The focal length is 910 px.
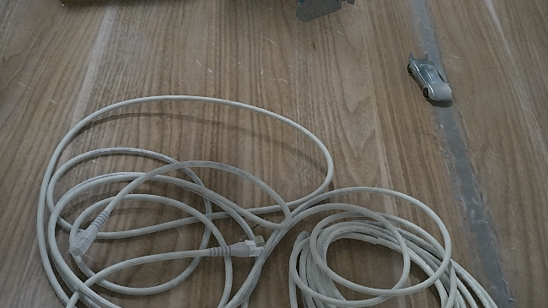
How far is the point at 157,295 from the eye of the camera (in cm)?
66.9

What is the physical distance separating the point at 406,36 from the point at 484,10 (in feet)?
0.482

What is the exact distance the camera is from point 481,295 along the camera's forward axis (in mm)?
717

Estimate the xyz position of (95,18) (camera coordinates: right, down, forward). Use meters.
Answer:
(-0.184, -0.140, 0.949)

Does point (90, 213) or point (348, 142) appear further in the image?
point (348, 142)

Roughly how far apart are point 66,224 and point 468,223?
0.344 m

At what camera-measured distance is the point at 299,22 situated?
1021 millimetres

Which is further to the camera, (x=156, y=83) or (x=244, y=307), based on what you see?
(x=156, y=83)

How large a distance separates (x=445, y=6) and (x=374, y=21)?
117mm

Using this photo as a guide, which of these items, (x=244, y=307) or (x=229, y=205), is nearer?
(x=244, y=307)

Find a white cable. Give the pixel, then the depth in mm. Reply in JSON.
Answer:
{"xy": [251, 250], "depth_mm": 696}

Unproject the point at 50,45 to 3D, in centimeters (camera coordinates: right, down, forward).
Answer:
(-21.8, -10.6, 89.5)

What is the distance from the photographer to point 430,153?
871 millimetres

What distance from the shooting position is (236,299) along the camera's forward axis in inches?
25.96

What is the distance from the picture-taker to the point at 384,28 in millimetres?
1046

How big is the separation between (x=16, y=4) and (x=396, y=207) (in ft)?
1.458

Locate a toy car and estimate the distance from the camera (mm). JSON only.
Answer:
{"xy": [441, 89], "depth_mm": 937}

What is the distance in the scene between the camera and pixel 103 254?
69.1 cm

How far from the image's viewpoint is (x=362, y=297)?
0.705m
